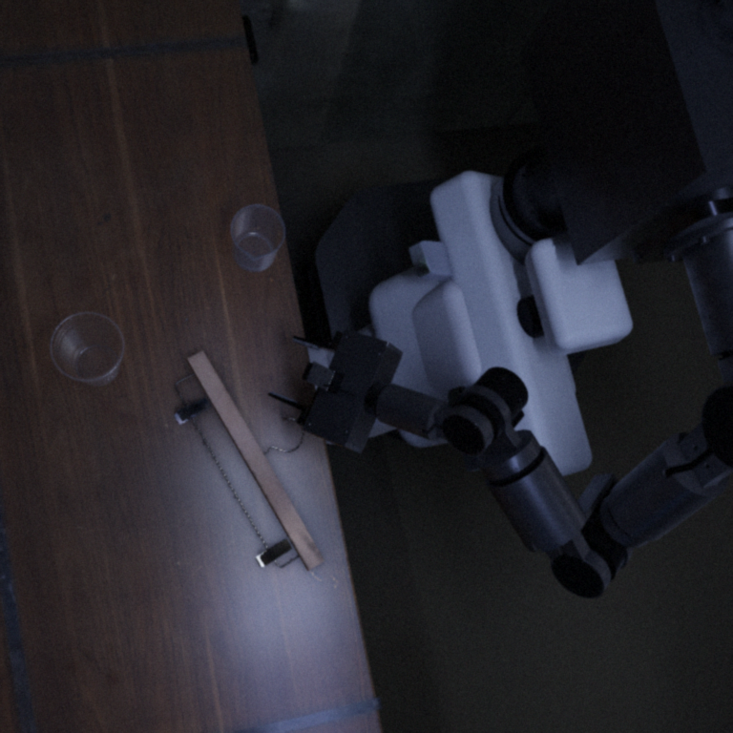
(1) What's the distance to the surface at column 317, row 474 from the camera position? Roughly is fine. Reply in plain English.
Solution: Looking through the camera, the surface at column 317, row 474 is about 4 ft away.
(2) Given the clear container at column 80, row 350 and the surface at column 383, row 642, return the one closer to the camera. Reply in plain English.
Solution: In the depth comparison of the clear container at column 80, row 350 and the surface at column 383, row 642, the closer one is the clear container at column 80, row 350.
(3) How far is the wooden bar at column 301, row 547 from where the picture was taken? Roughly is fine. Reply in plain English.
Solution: The wooden bar at column 301, row 547 sits 4 ft from the camera.
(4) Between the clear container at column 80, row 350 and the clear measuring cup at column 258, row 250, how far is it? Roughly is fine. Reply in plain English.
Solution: The vector from the clear measuring cup at column 258, row 250 to the clear container at column 80, row 350 has a length of 1 ft.
